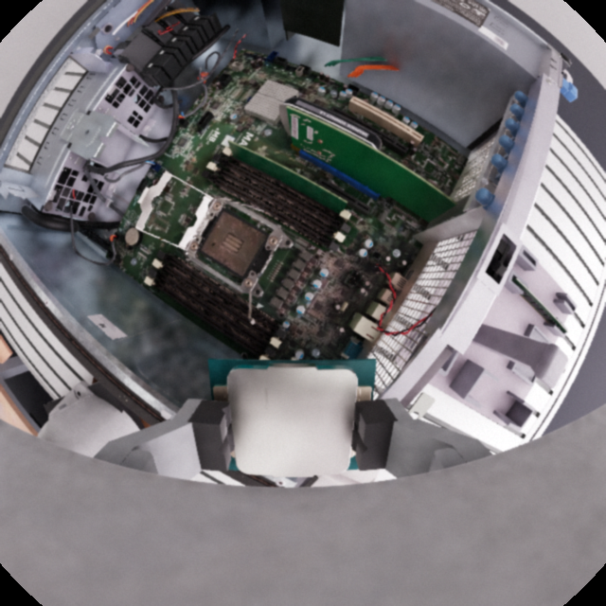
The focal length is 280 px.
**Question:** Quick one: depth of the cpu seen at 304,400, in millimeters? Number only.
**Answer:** 81

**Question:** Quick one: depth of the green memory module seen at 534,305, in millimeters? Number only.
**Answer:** 262

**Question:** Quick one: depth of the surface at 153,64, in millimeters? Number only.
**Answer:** 189

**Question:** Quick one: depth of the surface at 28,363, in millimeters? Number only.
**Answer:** 330

